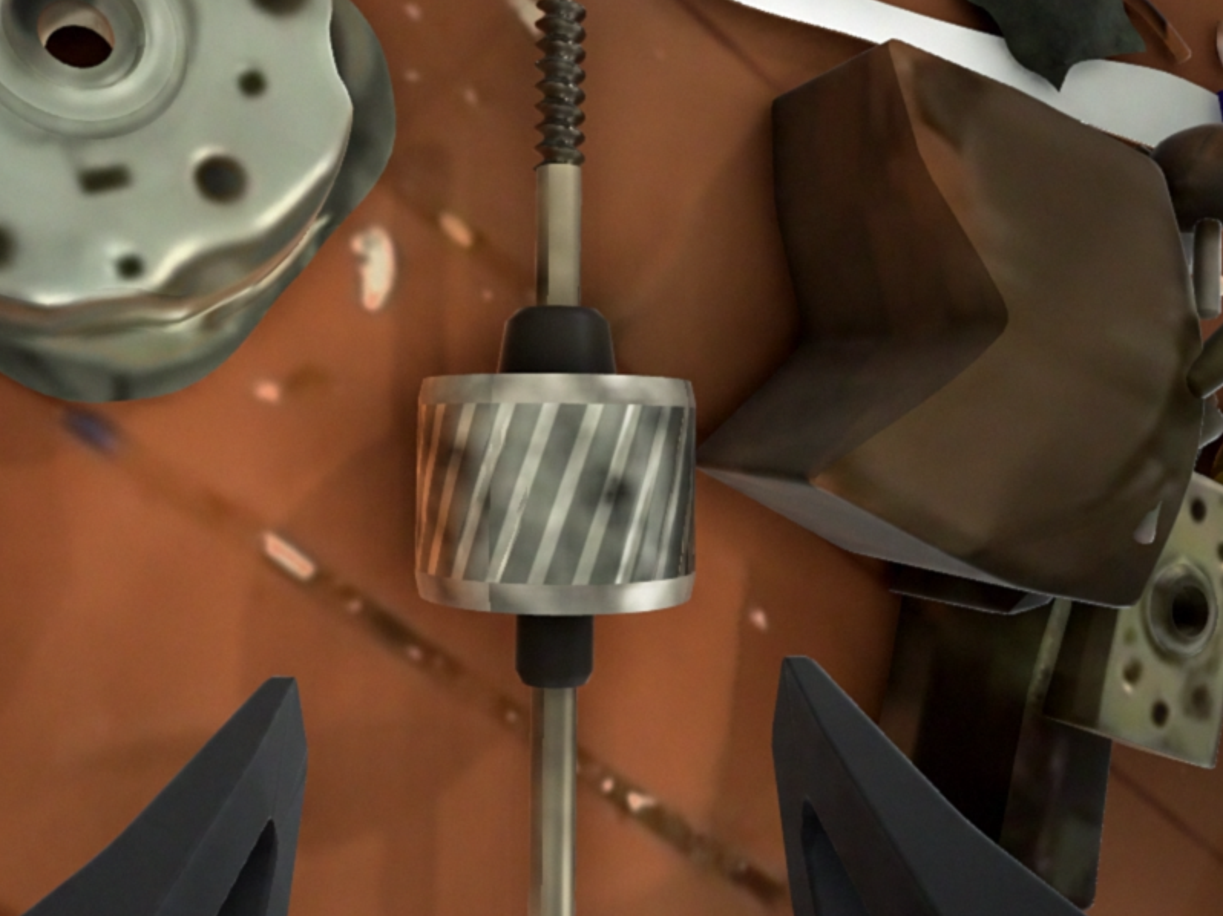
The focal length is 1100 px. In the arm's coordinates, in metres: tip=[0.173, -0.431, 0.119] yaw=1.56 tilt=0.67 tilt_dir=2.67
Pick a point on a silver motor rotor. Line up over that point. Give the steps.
Silver motor rotor: at (508, 458)
Spot straight below the gripper: (424, 621)
Gap right in the image ~ 0.003 m
Gap up in the image ~ 0.027 m
Image right, in the arm's axes = (cos(yaw), sin(yaw)) = (cos(1.56), sin(1.56)) = (0.011, 1.000)
Image up, in the arm's axes = (-sin(yaw), cos(yaw)) = (-1.000, 0.011)
Move = gap right * image right + gap up * image up = 0.003 * (0.011, 1.000) + 0.027 * (-1.000, 0.011) = (-0.027, 0.003) m
Goal = tip + move = (0.173, -0.431) + (-0.027, 0.003) = (0.146, -0.428) m
Length of the move = sqrt((-0.027)**2 + 0.003**2) = 0.027 m
Lined up already (within 0.02 m)? 0.027 >= 0.02, so no
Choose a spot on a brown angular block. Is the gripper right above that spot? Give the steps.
Brown angular block: at (1012, 463)
Spot straight below the gripper: (424, 621)
Gap right in the image ~ 0.072 m
Gap up in the image ~ 0.027 m
Image right, in the arm's axes = (cos(yaw), sin(yaw)) = (cos(1.56), sin(1.56)) = (0.011, 1.000)
Image up, in the arm's axes = (-sin(yaw), cos(yaw)) = (-1.000, 0.011)
Move = gap right * image right + gap up * image up = 0.072 * (0.011, 1.000) + 0.027 * (-1.000, 0.011) = (-0.026, 0.072) m
Goal = tip + move = (0.173, -0.431) + (-0.026, 0.072) = (0.147, -0.359) m
Length of the move = sqrt((-0.026)**2 + 0.072**2) = 0.077 m
Lined up (within 0.02 m)? 0.077 >= 0.02, so no
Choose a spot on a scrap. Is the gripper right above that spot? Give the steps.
Scrap: at (1151, 16)
Spot straight below the gripper: (424, 621)
Gap right in the image ~ 0.161 m
Gap up in the image ~ 0.121 m
Image right, in the arm's axes = (cos(yaw), sin(yaw)) = (cos(1.56), sin(1.56)) = (0.011, 1.000)
Image up, in the arm's axes = (-sin(yaw), cos(yaw)) = (-1.000, 0.011)
Move = gap right * image right + gap up * image up = 0.161 * (0.011, 1.000) + 0.121 * (-1.000, 0.011) = (-0.119, 0.162) m
Goal = tip + move = (0.173, -0.431) + (-0.119, 0.162) = (0.054, -0.269) m
Length of the move = sqrt((-0.119)**2 + 0.162**2) = 0.201 m
Lined up (within 0.02 m)? 0.201 >= 0.02, so no
